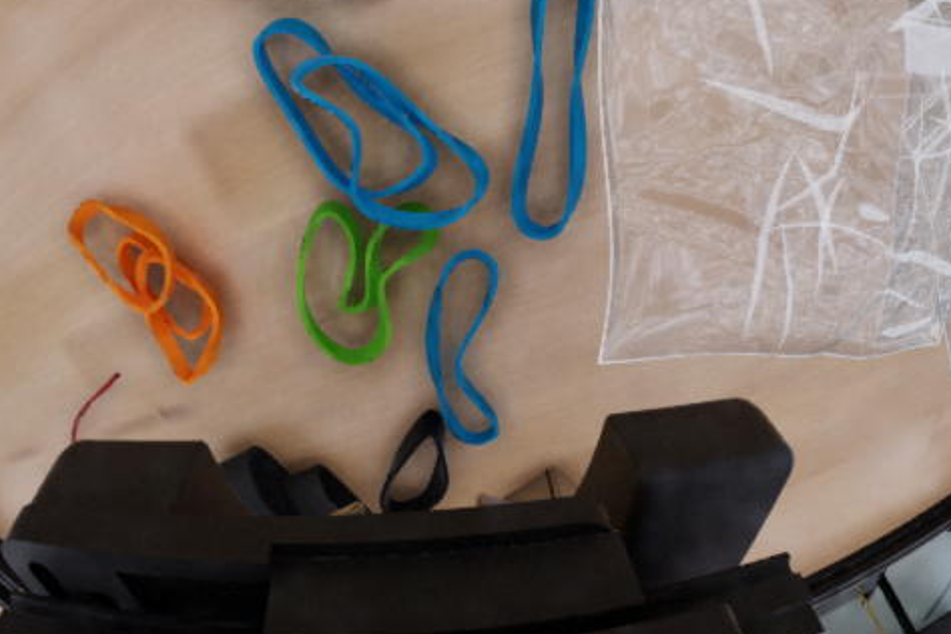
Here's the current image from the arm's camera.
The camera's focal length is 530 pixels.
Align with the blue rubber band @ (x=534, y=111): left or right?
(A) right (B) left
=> A
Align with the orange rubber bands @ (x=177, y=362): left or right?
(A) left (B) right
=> A
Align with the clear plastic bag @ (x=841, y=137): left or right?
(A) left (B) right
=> B
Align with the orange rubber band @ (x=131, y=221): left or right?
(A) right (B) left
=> B
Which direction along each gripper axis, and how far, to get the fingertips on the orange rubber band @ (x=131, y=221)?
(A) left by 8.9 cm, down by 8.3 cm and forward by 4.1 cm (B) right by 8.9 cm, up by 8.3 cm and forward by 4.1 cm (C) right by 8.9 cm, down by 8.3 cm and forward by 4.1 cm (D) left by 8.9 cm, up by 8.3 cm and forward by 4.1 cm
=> D
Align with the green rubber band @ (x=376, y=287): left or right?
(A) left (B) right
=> A
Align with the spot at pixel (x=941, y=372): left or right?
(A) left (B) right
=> B
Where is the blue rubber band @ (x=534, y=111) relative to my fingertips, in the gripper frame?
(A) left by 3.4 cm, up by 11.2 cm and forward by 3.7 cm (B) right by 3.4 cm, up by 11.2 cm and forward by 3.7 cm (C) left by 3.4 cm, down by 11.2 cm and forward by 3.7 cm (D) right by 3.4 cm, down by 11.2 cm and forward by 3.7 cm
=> B
